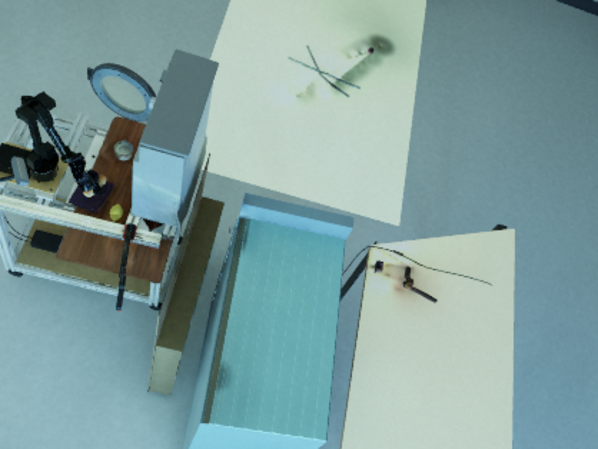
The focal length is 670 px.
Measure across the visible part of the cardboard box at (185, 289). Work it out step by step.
Physical size ≈ 81.4 cm
Edges: (157, 391), (212, 198)
Size in the image = √((212 - 157)² + (391 - 198)²) = 201 px
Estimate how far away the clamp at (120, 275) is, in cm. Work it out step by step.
Physical size ≈ 28.0 cm
Edges: (115, 306), (131, 223)
Size in the image = √((131 - 115)² + (306 - 223)²) = 85 px
Distance = focal length × physical size / size in the image = 670 × 28.0 / 85 = 220.7 cm
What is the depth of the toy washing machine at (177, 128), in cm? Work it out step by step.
Physical size ≈ 57.3 cm
Edges: (150, 220), (200, 57)
Size in the image = √((200 - 150)² + (220 - 57)²) = 170 px
Distance = focal length × physical size / size in the image = 670 × 57.3 / 170 = 225.8 cm
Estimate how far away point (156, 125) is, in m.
1.967
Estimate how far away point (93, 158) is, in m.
2.414
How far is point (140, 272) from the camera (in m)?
2.249
